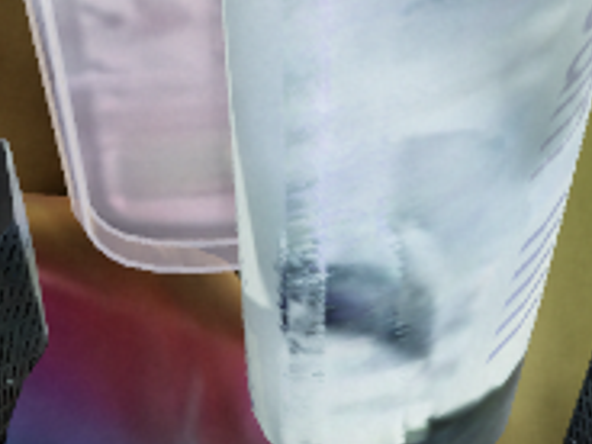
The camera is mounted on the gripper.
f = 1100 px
The depth of the spot at (x=262, y=11) is 138mm.
From where the picture was taken, the tall white tube at (x=407, y=65) is about 132mm away.
Of the spot at (x=17, y=127) and the spot at (x=542, y=259), the one nearer the lens is the spot at (x=542, y=259).
From the lens, the spot at (x=194, y=278) is about 248mm away.
The picture puts the spot at (x=477, y=423) at a depth of 195mm.
As the crow flies, the spot at (x=159, y=358) to the tall white tube at (x=407, y=65) is 103mm.
Seen from the camera, the spot at (x=165, y=345) lies at a depth of 219mm.
Measured from the camera, the spot at (x=159, y=358) is 216mm away.
